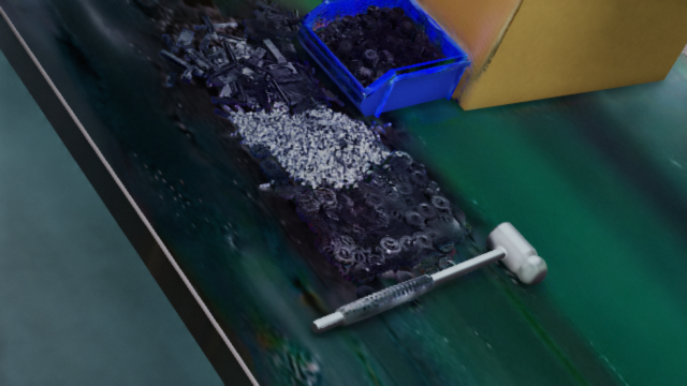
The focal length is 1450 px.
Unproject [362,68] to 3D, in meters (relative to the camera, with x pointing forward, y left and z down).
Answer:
(1.468, -0.019, -0.126)

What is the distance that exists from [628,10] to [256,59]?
1.354 feet

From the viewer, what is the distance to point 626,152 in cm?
158.5

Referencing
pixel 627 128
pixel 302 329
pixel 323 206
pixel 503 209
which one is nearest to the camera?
pixel 302 329

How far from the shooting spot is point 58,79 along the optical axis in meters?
1.350

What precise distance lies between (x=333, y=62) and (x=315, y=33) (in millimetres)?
53

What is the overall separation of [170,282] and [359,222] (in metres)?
0.196

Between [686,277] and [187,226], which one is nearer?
[187,226]

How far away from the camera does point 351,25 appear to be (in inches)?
59.12

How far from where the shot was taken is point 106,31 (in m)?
1.428

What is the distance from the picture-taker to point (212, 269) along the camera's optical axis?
4.064 feet

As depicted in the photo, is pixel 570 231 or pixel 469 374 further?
pixel 570 231

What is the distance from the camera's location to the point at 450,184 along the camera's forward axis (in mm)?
1437

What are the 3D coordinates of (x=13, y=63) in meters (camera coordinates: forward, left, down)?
(1.396, 0.317, -0.124)

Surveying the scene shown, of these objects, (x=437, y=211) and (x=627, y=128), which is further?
(x=627, y=128)

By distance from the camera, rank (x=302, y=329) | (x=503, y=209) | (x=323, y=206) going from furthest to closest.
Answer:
(x=503, y=209) > (x=323, y=206) > (x=302, y=329)

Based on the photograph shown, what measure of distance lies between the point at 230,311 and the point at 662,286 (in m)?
0.467

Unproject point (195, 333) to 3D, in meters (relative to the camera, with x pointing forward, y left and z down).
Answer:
(1.222, 0.124, 0.119)

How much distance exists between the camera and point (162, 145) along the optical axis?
1.333 m

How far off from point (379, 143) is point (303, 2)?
229mm

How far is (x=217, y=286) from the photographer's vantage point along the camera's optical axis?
122.6 centimetres

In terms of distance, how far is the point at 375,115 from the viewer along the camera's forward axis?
1475 mm

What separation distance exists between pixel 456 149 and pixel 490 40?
0.118 metres
